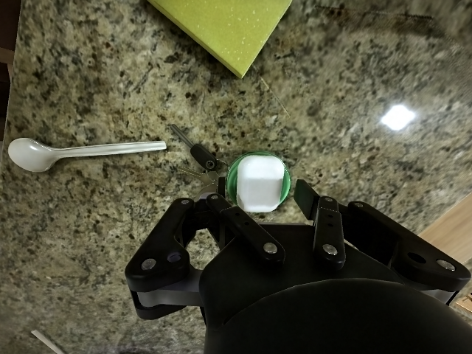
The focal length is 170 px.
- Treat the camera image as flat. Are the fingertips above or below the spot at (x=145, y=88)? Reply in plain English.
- In the camera image, the fingertips are below the spot at (x=145, y=88).
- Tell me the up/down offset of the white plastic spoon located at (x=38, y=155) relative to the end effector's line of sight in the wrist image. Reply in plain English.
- 3 cm up relative to the gripper axis.
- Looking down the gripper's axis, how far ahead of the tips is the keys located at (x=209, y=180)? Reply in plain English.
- Something like 2 cm.
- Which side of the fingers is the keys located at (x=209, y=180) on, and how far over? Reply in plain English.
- About 5 cm to the left.
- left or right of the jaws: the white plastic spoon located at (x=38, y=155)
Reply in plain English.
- Left, that's it.
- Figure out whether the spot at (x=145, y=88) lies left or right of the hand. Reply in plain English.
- Looks like left.
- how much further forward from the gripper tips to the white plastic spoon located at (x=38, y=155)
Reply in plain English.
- 2 cm forward.
